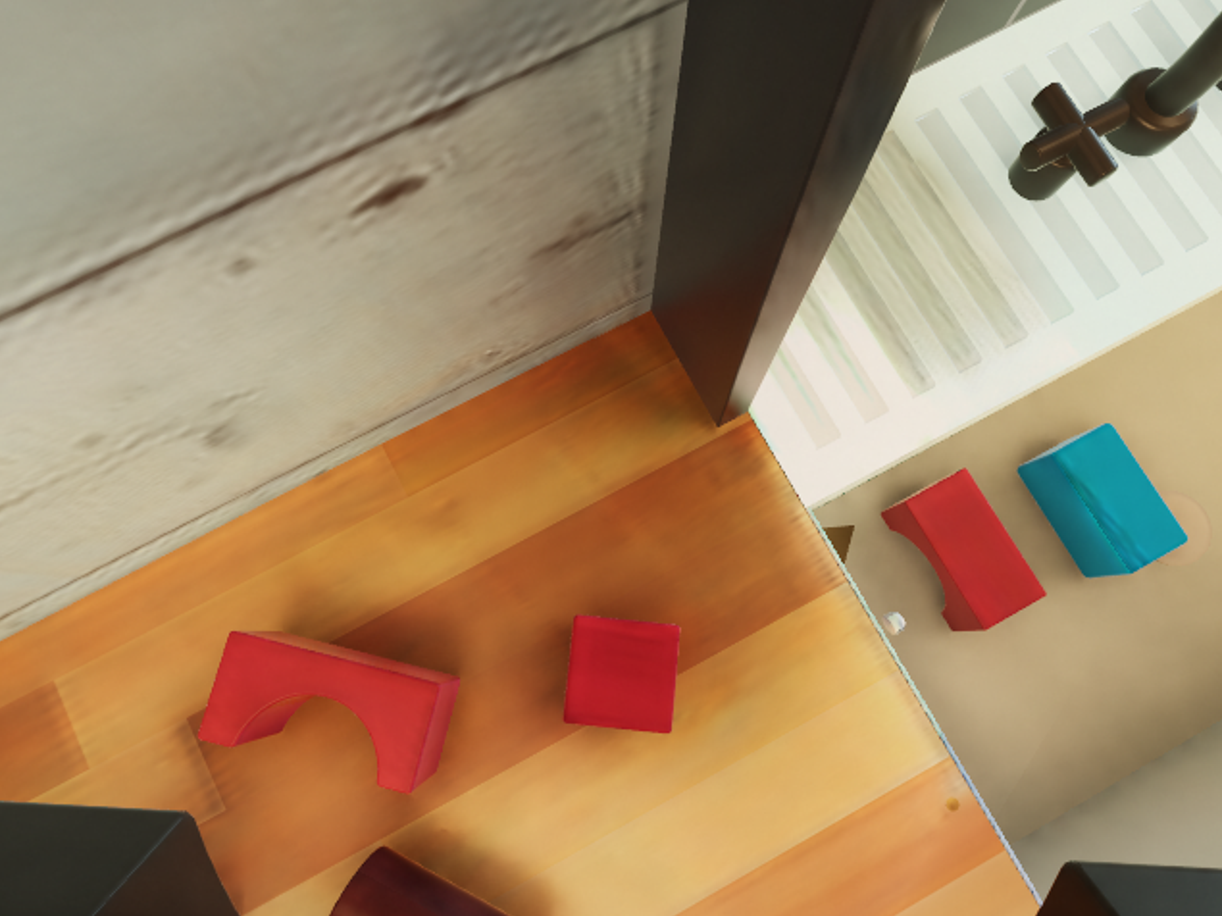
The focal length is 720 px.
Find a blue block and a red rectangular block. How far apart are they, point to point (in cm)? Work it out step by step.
Blue block: pixel (1086, 507), depth: about 29.3 cm
Red rectangular block: pixel (986, 587), depth: about 28.8 cm
Offset across the image: about 5.4 cm
Depth offset = 29.3 - 28.8 = 0.5 cm
Total distance = sqrt(offset across the image^2 + depth offset^2) = sqrt(5.4^2 + 0.5^2) = 5.4 cm
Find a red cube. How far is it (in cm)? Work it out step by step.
Pixel: (628, 676)
Opposite edges: (616, 729), (627, 620)
Span in pixels = sqrt((627 - 616)^2 + (729 - 620)^2) = 110 px
Real span: about 2.9 cm
Depth = focal length * real span / span in pixels = 720 * 2.9 / 110 = 19.0 cm
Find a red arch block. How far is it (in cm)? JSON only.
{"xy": [239, 703], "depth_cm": 19.2}
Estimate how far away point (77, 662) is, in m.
0.223
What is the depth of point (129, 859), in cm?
4.6
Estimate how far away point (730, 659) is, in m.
0.222
